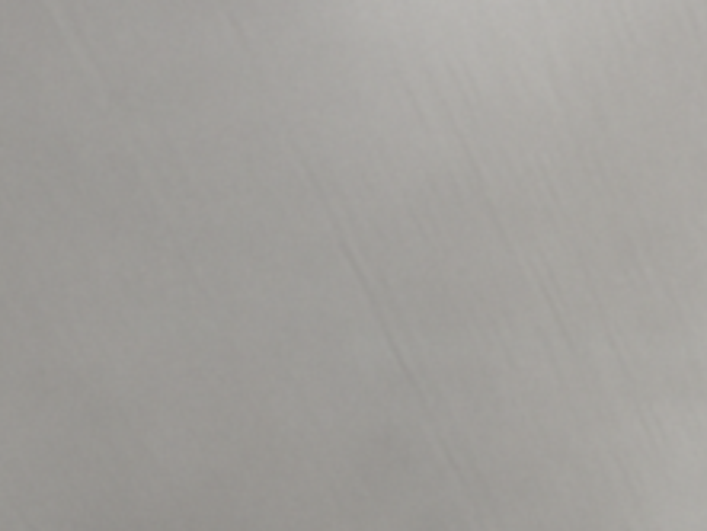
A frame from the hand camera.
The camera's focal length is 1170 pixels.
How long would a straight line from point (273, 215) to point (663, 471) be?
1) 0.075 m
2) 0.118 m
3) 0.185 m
2
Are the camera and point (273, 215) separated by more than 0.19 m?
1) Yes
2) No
1
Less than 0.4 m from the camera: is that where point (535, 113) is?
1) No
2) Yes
2
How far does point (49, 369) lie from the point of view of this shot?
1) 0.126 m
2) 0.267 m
2
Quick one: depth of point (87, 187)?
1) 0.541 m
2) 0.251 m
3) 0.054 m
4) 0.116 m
2
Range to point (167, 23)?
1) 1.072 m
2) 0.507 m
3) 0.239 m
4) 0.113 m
3
